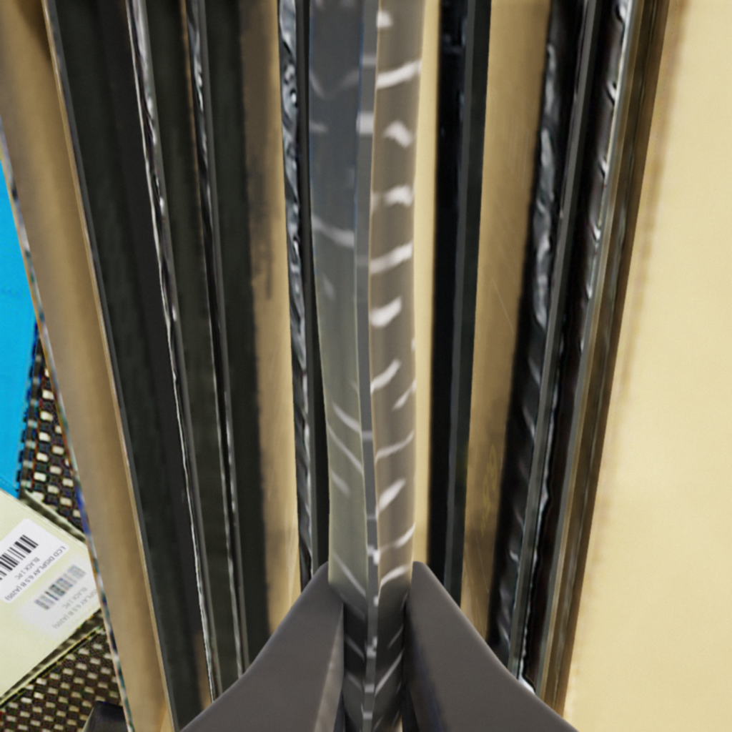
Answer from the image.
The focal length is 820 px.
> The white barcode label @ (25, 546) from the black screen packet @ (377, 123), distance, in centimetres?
It comes to 25.2 cm.
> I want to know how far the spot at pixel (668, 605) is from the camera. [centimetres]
Estimated at 15.2 cm.
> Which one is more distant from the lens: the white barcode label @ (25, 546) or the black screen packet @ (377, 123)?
The white barcode label is further.
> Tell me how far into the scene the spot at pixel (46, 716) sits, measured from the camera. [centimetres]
Its depth is about 31.9 cm.
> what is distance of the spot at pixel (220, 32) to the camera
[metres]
Depth: 0.114 m.
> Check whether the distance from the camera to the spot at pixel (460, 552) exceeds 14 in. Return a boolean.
False
